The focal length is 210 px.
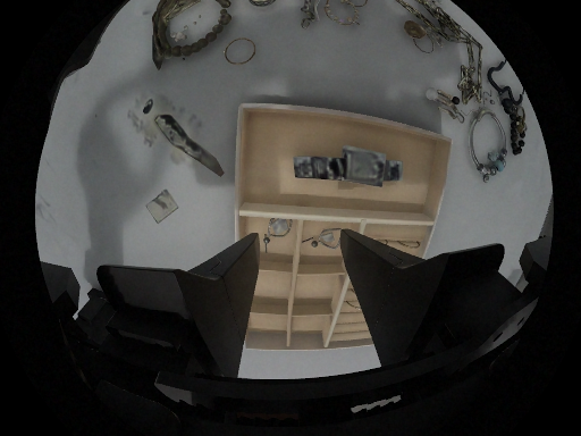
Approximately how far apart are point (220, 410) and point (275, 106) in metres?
0.134

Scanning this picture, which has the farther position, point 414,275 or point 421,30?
point 421,30

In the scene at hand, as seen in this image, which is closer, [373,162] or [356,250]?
[356,250]

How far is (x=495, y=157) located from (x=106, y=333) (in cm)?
47.0

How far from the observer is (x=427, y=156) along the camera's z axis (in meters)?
0.142

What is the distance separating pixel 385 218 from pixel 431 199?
0.171ft

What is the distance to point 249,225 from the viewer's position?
6.29 inches

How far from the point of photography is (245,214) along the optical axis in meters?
0.135

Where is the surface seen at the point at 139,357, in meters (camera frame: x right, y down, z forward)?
(-0.037, 0.034, 0.034)

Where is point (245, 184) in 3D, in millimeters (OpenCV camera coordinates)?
(-32, -24, 148)

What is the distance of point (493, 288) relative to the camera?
0.113 feet

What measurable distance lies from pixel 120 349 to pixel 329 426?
5.4 cm

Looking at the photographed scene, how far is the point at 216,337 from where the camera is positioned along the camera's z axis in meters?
0.052

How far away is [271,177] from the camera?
0.147 metres

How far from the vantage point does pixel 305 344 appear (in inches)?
7.76

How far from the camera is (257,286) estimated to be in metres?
0.182

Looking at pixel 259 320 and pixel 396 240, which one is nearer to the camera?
pixel 396 240

